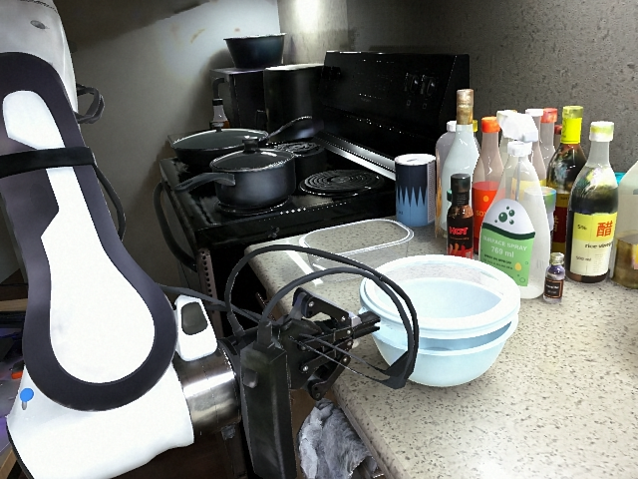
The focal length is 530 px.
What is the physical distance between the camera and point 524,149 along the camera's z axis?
76.3 cm

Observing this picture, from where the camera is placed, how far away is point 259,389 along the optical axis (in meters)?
0.429

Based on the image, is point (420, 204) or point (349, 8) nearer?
point (420, 204)

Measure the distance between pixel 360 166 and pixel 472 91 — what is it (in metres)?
0.548

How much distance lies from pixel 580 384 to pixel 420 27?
108.9 centimetres

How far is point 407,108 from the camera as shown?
4.299 ft

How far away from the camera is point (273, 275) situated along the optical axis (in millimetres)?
976

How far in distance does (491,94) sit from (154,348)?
1.063 meters

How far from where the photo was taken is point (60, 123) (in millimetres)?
374

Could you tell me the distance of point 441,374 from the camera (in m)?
0.596

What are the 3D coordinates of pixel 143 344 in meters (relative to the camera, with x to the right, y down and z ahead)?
(-0.119, 0.071, 0.362)

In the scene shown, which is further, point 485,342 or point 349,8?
point 349,8

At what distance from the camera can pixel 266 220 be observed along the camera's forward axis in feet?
3.664

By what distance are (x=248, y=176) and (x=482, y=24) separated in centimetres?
62.4

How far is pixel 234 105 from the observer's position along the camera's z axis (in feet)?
7.034

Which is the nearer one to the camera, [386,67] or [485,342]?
[485,342]

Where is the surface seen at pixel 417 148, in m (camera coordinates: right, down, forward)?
(0.244, -0.227, 1.324)
